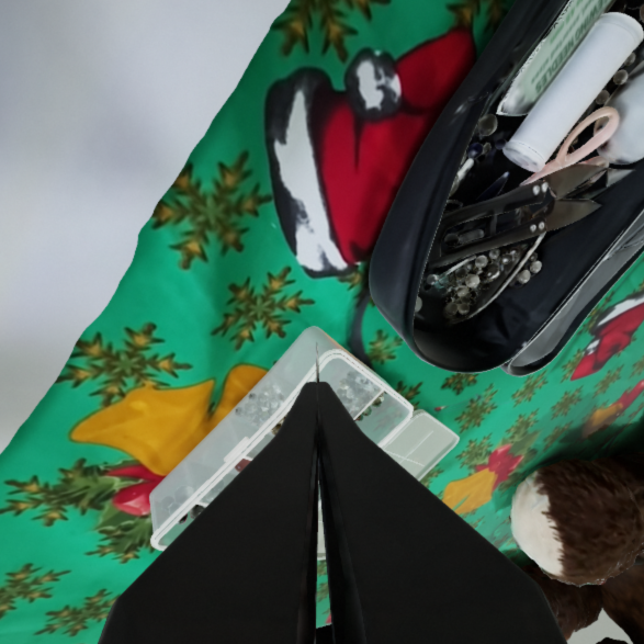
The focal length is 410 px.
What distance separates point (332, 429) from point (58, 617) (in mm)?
276

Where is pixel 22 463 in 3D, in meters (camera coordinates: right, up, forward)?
(-0.130, -0.061, 0.177)

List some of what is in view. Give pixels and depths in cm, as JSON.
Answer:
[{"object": "white thread spool", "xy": [620, 41], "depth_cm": 15.8}, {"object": "black thread snips", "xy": [582, 172], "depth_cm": 19.2}, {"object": "pink-handled small scissors", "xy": [562, 158], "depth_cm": 18.4}]

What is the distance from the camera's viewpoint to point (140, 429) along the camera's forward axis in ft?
0.637

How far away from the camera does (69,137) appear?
0.116m

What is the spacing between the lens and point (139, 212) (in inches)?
5.45

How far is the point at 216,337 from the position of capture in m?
0.183

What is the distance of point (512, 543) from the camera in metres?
0.638

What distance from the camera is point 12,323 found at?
140mm

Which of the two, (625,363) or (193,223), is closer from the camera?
(193,223)

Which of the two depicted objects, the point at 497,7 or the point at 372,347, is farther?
the point at 372,347

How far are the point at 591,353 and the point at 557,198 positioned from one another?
24.7cm

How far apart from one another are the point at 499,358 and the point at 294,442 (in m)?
0.195

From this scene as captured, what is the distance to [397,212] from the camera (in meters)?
0.179

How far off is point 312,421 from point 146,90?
10.7 centimetres

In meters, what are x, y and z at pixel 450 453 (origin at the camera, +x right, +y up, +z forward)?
(0.113, -0.115, 0.362)

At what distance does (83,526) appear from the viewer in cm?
21.3
